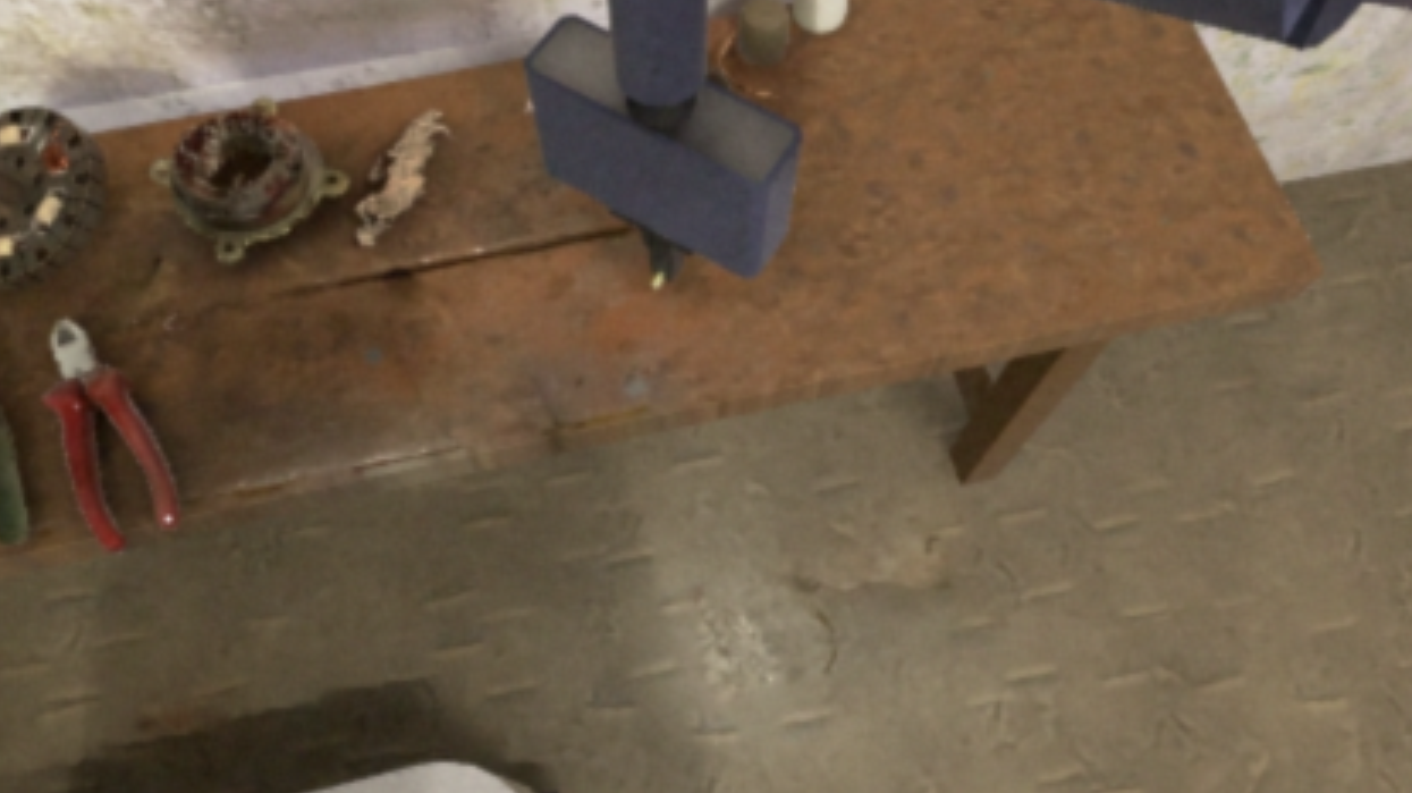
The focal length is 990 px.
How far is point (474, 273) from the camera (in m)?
0.719
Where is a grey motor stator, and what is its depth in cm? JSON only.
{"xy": [59, 192], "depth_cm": 68.5}
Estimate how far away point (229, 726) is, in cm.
107.3
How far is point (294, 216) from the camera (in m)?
0.708
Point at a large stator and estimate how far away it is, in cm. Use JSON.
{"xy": [192, 192], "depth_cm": 68.3}
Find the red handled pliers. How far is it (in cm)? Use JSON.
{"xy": [107, 382], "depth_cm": 65.6}
